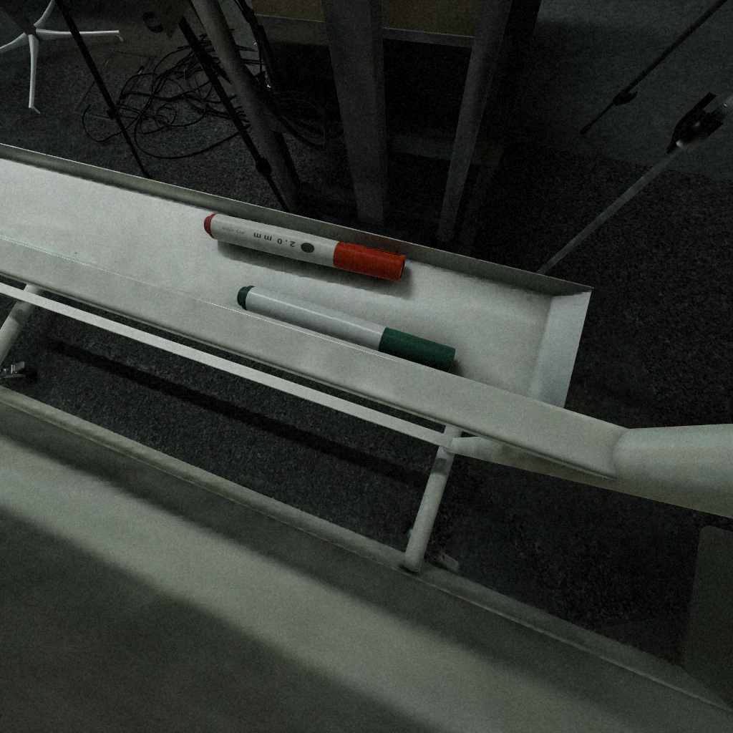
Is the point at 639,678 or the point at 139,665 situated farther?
the point at 639,678

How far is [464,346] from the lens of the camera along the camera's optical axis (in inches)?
7.42

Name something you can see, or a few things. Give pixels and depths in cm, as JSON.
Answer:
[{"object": "red marker", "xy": [303, 248], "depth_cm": 19.6}, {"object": "chair", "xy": [37, 37], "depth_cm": 124.9}]

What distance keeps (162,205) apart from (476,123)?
52.0 cm

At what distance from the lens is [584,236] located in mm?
520

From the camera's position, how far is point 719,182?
2.922 ft

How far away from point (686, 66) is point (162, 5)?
1.476m

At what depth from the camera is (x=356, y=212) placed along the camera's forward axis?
0.951 metres

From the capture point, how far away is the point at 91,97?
1.233 m

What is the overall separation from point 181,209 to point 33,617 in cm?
38.4

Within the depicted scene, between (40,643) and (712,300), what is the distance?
136.7 cm

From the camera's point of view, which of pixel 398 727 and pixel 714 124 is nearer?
pixel 398 727

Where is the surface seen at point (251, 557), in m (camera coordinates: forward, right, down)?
(0.511, -0.188, 0.312)

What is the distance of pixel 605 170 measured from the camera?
935 millimetres

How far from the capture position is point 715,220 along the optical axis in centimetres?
86.6

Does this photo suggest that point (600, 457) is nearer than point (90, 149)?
Yes

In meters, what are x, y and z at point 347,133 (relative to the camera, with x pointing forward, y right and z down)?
(0.664, -0.040, -0.495)

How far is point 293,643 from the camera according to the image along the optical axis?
14.12 inches
